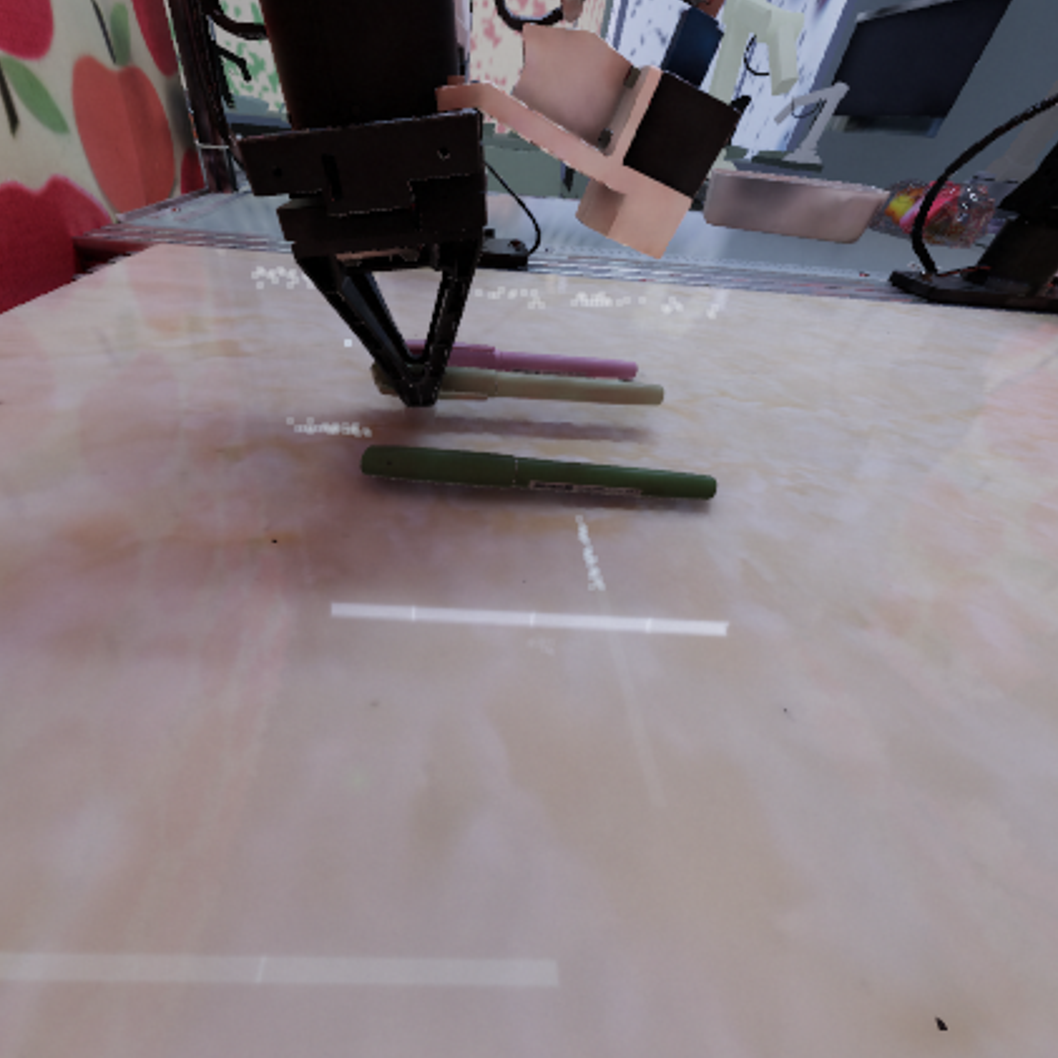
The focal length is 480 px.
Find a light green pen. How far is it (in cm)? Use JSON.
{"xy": [574, 393], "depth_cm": 22.2}
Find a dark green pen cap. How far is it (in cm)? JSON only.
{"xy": [456, 463], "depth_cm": 17.9}
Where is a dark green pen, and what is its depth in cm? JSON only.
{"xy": [531, 476], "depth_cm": 18.1}
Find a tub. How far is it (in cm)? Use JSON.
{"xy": [805, 209], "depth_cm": 69.6}
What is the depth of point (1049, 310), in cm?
49.4
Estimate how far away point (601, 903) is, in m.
0.091
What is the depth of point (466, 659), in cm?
12.9
